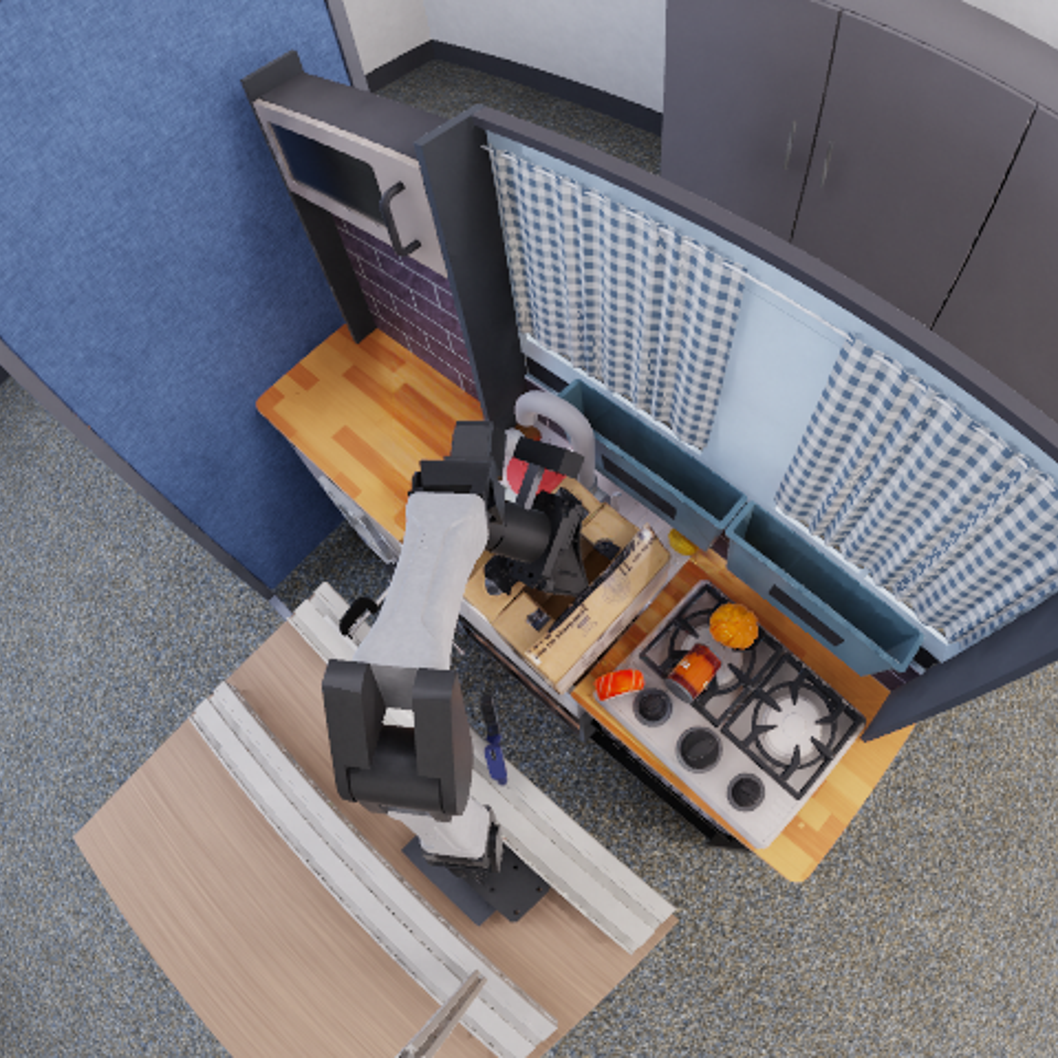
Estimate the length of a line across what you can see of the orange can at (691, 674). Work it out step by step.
Actual size ≈ 7.2 cm
Edge pixels: (674, 695), (713, 650)
Size in the image = √((713 - 674)² + (695 - 650)²) = 60 px
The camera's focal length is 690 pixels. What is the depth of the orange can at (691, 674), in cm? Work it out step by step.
Depth = focal length · actual size / size in the image = 690 · 7.2 / 60 = 82.8 cm
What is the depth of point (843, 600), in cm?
75.3
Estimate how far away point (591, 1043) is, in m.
1.09
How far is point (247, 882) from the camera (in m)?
0.81
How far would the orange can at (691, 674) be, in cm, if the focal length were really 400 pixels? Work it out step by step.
Depth = focal length · actual size / size in the image = 400 · 7.2 / 60 = 48.0 cm
